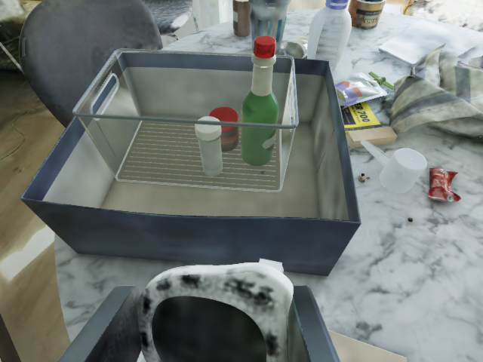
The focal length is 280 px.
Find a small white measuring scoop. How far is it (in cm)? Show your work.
Position in the image: (406, 167)
Endpoints: (387, 188), (394, 152)
Apparent size = sqrt((394 - 387)^2 + (188 - 152)^2) = 37 px
Actual size: about 5.3 cm
Distance = focal length * actual size / apparent size = 280 * 5.3 / 37 = 40.1 cm
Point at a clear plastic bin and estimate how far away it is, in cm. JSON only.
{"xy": [179, 154], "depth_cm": 35.0}
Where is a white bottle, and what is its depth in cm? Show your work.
Position in the image: (323, 26)
Endpoints: (308, 30), (347, 43)
Apparent size = sqrt((347 - 308)^2 + (43 - 30)^2) = 41 px
Actual size: about 7.8 cm
Distance = focal length * actual size / apparent size = 280 * 7.8 / 41 = 53.3 cm
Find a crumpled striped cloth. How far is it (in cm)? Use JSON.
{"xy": [453, 99], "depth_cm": 42.8}
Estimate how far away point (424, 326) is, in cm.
29.8
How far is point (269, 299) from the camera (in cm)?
6.9
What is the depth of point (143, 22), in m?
0.874
